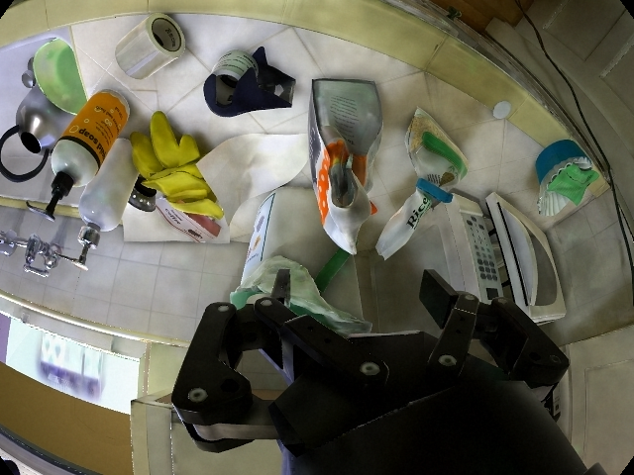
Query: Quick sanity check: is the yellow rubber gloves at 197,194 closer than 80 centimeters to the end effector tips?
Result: Yes
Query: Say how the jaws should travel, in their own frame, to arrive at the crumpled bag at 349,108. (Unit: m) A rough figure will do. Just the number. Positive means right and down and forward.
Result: 0.01, -0.13, 0.11
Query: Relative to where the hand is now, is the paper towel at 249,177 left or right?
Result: left
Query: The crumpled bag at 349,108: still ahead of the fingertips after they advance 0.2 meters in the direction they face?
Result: No
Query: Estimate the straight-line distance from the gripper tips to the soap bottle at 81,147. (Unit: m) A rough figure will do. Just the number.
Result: 0.31
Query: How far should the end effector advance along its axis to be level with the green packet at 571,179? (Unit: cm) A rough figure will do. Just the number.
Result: 14
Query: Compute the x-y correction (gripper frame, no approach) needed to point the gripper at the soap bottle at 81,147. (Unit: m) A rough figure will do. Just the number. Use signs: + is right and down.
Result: -0.28, -0.11
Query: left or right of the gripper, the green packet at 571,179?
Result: right
